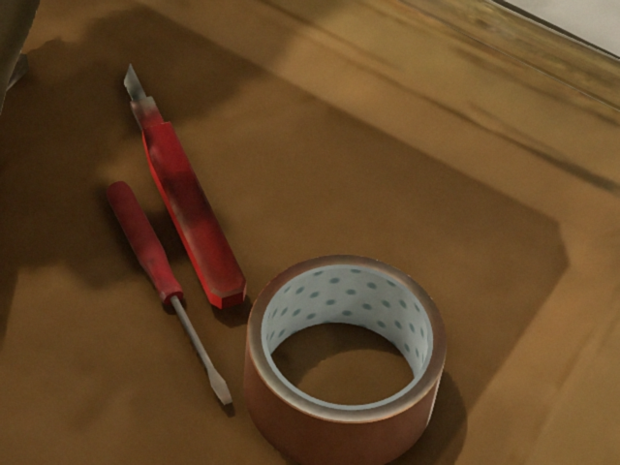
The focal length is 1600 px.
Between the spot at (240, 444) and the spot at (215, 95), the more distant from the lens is the spot at (215, 95).
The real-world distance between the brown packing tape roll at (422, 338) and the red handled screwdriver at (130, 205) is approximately 18.5 centimeters.
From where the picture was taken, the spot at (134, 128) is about 94.3 centimeters away.
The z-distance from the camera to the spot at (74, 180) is 91.7 centimeters.
